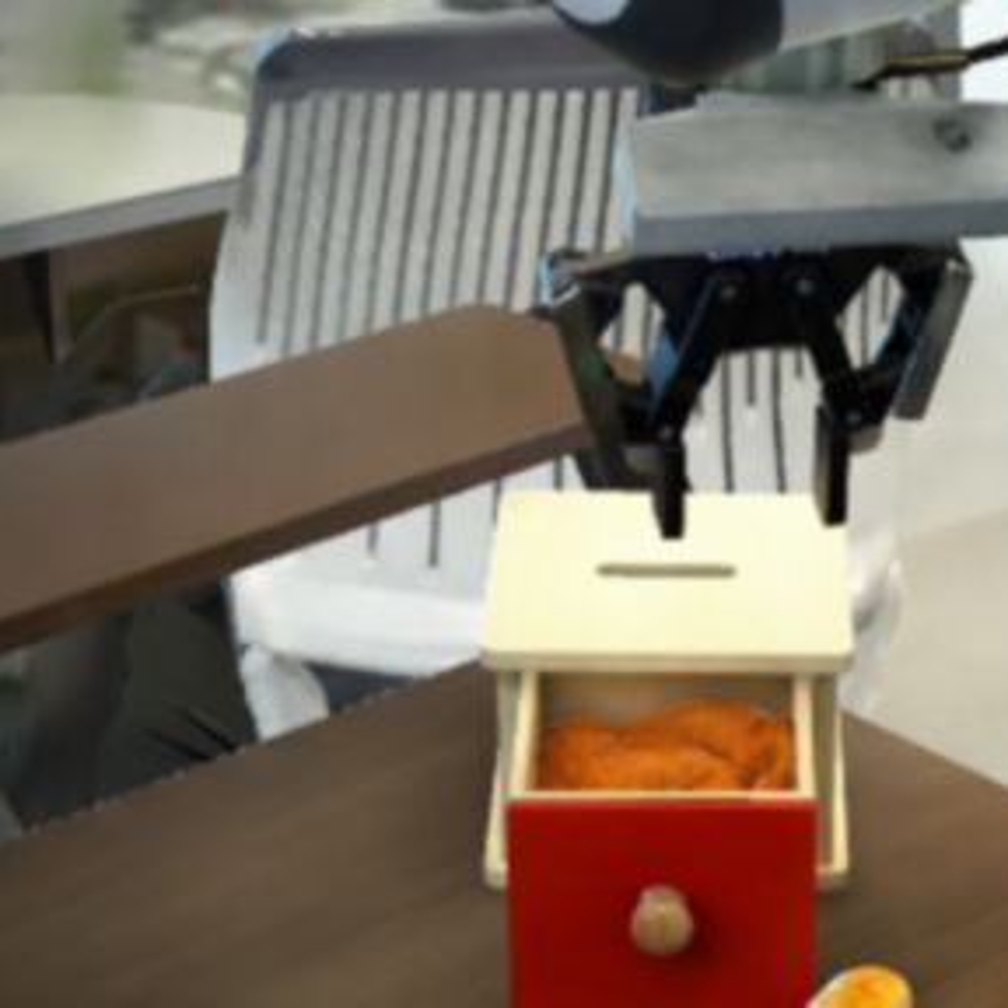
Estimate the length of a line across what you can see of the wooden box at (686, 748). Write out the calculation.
Real span ≈ 13.5 cm
Edges: (501, 748), (839, 748)
Span in pixels = 839 - 501 = 338 px
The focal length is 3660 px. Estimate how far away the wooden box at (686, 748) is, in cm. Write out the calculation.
Distance = focal length · real span / span in pixels = 3660 · 13.5 / 338 = 146.2 cm
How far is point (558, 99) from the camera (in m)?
2.011
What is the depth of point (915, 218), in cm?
108.7
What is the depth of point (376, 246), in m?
2.100
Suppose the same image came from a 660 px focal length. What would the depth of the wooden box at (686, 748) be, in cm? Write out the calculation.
Distance = focal length · real span / span in pixels = 660 · 13.5 / 338 = 26.4 cm
